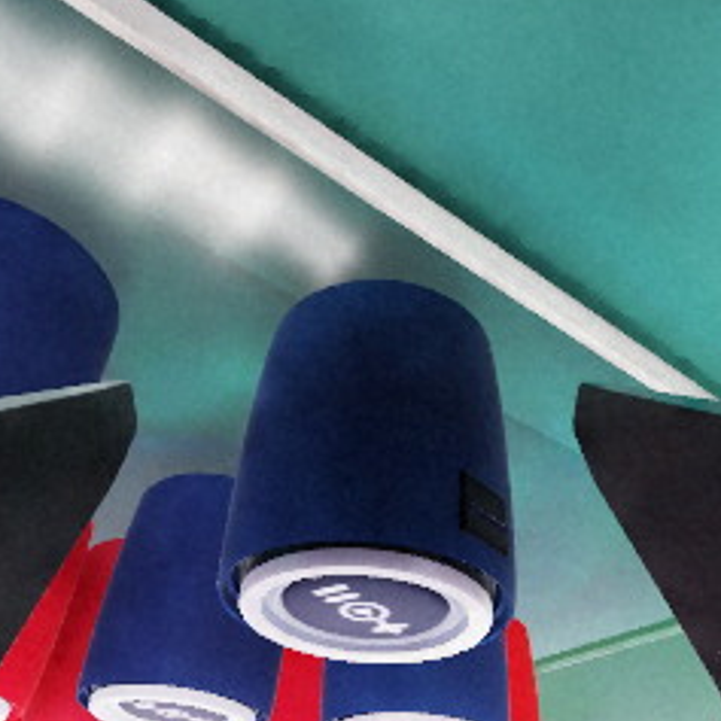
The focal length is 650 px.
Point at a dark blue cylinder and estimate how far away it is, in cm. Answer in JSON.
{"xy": [397, 503], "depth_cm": 16.0}
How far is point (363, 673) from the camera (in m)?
0.273
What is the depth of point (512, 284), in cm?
20.6
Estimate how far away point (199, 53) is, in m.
0.168
